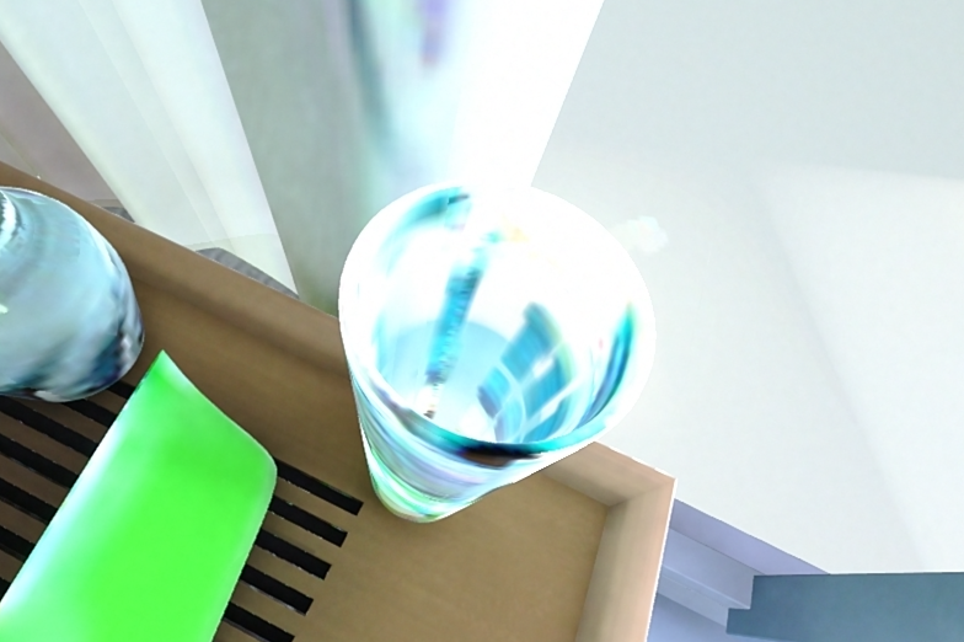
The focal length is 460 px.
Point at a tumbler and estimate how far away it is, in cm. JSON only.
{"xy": [478, 289], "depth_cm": 9.0}
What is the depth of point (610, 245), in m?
0.066
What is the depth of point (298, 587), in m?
0.137
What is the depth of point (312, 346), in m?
0.166
